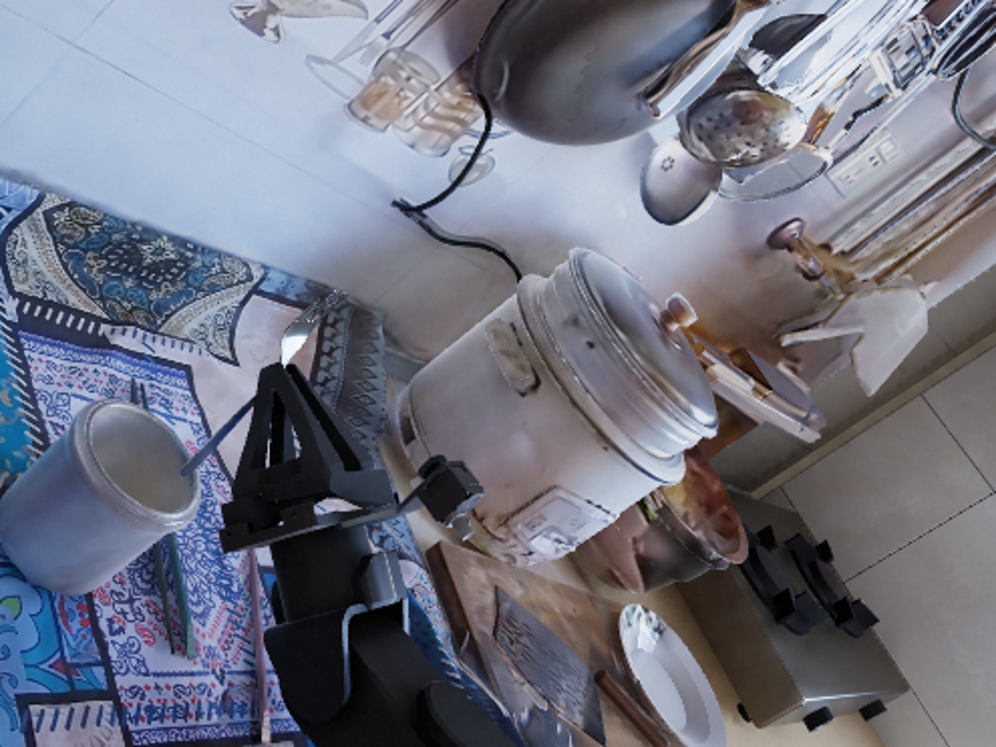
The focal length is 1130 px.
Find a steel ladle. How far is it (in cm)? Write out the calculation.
Position in the image: (685, 194)
Edges: (646, 161), (706, 209)
Span in pixels = √((706 − 646)² + (209 − 161)²) = 77 px
Physical span ≈ 7.8 cm
Distance = focal length × physical span / span in pixels = 1130 × 7.8 / 77 = 114.5 cm
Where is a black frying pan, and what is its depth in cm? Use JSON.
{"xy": [578, 73], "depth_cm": 89.1}
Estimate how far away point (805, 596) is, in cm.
164.3
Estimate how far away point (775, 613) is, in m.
1.553
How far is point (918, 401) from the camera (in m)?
2.020
